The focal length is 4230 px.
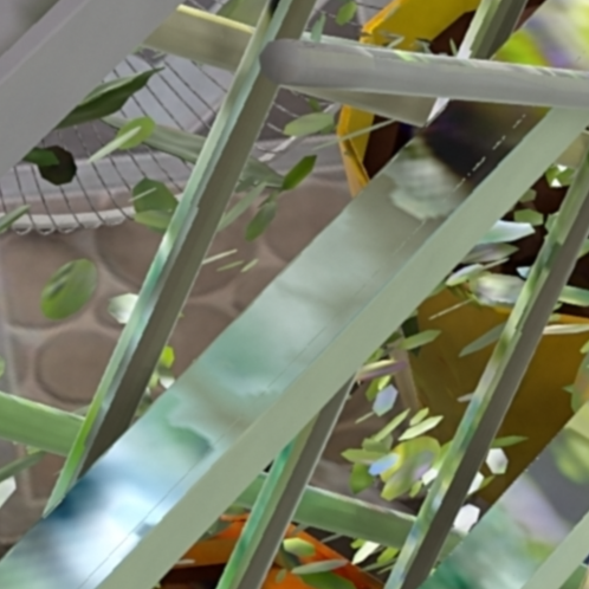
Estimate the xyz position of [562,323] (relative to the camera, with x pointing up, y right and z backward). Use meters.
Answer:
(-0.011, 0.097, -1.532)

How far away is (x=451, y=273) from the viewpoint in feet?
5.07

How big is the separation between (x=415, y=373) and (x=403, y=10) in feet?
0.46

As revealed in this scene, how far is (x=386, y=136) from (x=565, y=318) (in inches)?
5.16

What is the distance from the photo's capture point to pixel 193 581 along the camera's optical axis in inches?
64.88

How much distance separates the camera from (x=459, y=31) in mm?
1658

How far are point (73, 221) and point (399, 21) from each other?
36.9 centimetres

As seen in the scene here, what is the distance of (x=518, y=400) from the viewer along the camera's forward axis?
62.59 inches

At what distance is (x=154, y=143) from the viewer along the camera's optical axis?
150.4cm

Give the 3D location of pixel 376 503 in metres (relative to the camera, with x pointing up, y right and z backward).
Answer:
(-0.083, 0.033, -1.678)

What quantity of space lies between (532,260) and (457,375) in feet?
0.18

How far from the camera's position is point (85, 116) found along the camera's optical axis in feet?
4.93

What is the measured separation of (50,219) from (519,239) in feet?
1.45

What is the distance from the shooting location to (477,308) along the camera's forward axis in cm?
154.4

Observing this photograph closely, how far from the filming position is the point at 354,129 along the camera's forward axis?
1.60 metres

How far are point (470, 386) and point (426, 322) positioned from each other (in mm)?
33

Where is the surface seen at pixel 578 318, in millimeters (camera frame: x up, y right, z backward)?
(-9, 103, -1532)

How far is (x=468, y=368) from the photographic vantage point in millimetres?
1592
